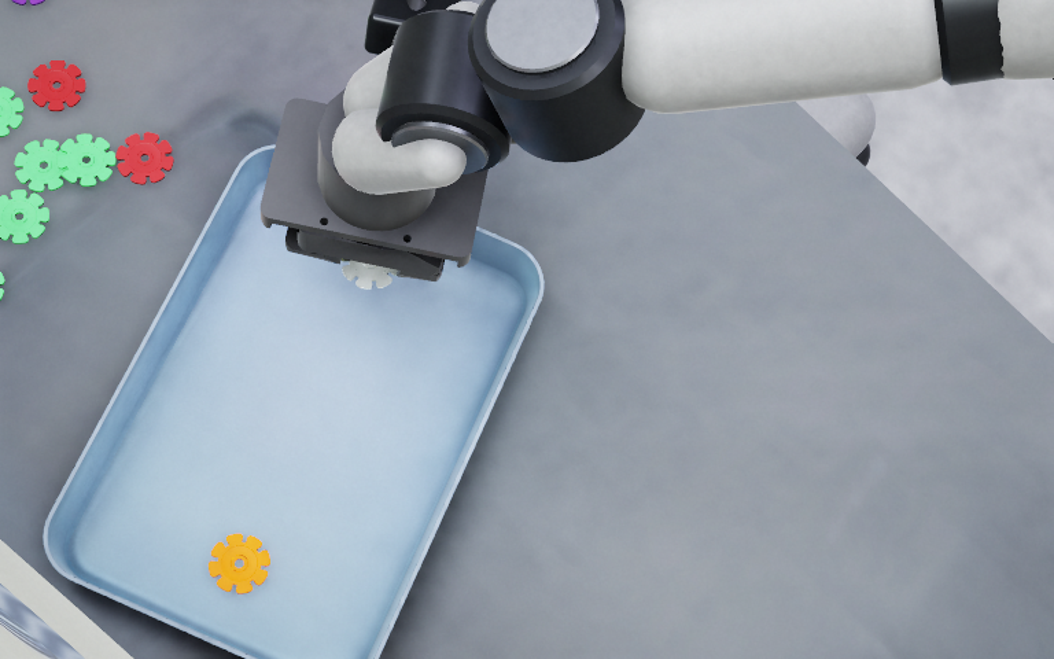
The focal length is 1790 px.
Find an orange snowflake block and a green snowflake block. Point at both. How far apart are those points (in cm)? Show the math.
Orange snowflake block: pixel (251, 566), depth: about 94.9 cm
Green snowflake block: pixel (74, 151), depth: about 101.8 cm
Gap in the image plane: about 25.2 cm
Depth gap = 101.8 - 94.9 = 6.9 cm
Distance = sqrt(gap in the image plane^2 + depth gap^2) = sqrt(25.2^2 + 6.9^2) = 26.1 cm
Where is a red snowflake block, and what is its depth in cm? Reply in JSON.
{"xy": [154, 168], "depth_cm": 102.2}
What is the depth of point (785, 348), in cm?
103.0
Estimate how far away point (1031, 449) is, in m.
1.026
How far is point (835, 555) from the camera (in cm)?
99.2
